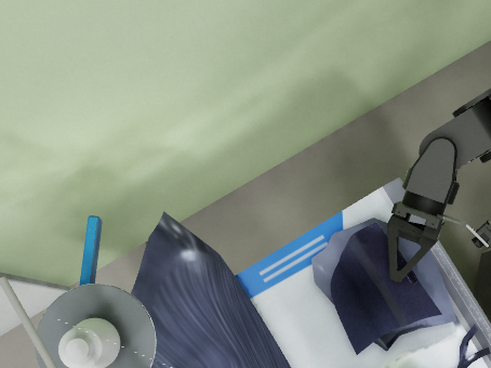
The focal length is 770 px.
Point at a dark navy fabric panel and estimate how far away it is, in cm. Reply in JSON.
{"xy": [368, 317], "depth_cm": 111.9}
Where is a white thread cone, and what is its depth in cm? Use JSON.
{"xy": [91, 354], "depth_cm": 72.6}
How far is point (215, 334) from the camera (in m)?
1.020
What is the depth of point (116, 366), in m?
0.840
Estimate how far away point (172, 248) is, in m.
1.036
